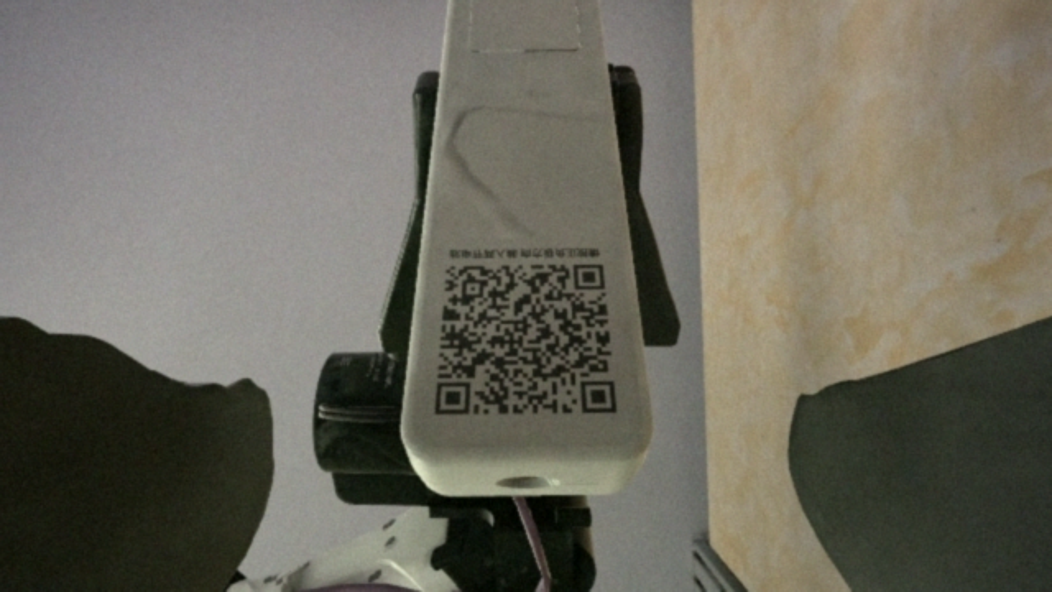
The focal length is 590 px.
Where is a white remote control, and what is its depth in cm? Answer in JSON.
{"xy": [526, 375], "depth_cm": 8.5}
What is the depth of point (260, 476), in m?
0.073
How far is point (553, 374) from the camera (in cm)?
8.5
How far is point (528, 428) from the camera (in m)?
0.081
